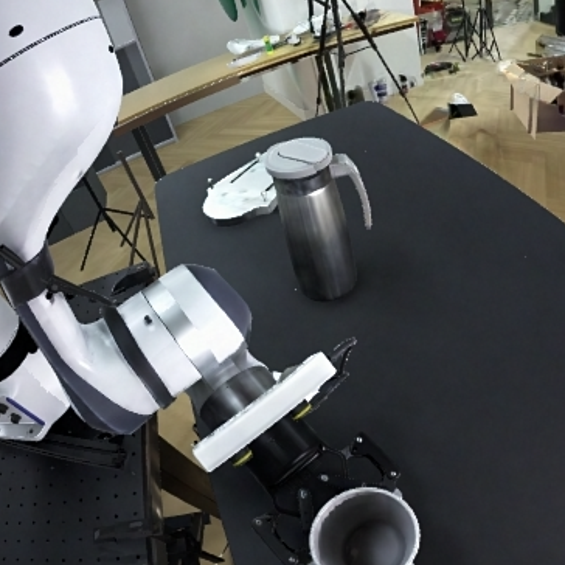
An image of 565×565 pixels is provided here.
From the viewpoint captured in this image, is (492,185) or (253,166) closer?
(492,185)

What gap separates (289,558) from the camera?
1.042ft

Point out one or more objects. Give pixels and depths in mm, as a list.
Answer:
- lidded container (308, 207): 507 mm
- mug (384, 547): 354 mm
- light grey lid (297, 151): 491 mm
- white slab (222, 208): 845 mm

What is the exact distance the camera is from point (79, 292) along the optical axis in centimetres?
28.1

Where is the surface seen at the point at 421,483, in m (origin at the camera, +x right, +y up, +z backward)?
(0.154, -0.228, -0.409)

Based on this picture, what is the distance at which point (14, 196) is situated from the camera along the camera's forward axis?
20.6 cm

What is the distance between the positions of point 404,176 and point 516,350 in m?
0.455

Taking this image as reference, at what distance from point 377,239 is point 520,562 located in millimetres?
542

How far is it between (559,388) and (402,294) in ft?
0.889

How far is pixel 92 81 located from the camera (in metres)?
0.200

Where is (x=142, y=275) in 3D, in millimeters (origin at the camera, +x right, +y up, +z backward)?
(-270, 11, -762)

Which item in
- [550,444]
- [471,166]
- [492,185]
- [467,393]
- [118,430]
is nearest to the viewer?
[118,430]

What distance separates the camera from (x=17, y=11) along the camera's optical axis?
0.496ft

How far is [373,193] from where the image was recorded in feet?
2.603

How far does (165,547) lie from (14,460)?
30.2 cm

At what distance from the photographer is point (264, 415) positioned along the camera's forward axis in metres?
0.311

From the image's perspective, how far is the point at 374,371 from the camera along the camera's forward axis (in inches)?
20.73

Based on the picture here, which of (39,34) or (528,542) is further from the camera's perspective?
(528,542)
